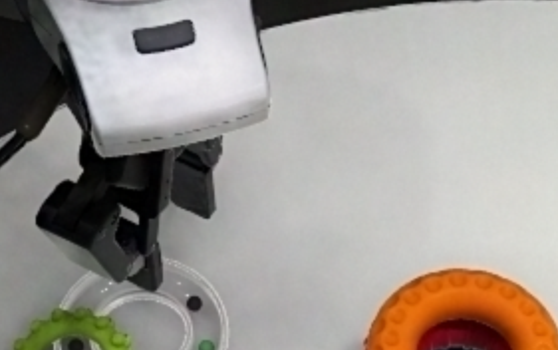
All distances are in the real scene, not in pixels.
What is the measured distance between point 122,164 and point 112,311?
167 millimetres

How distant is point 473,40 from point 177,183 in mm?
225

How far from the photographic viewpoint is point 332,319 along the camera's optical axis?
85.6 cm

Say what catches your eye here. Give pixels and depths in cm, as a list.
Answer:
- orange ring [421,305]: 77.0 cm

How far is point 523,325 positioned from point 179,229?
0.203m

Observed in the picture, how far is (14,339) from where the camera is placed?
2.780 feet

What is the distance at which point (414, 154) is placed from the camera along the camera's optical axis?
915 millimetres

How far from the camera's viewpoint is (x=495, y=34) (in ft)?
3.160

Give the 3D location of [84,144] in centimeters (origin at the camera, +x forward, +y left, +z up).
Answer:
(70.9, 7.9, 1.2)

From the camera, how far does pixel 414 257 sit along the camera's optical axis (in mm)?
877

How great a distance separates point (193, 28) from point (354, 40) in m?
0.349

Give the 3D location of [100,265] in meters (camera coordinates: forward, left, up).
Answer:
(0.726, 0.075, -0.038)

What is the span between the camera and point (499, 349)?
79.1 centimetres

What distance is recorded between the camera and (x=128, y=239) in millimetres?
758

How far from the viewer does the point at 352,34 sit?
0.962 m
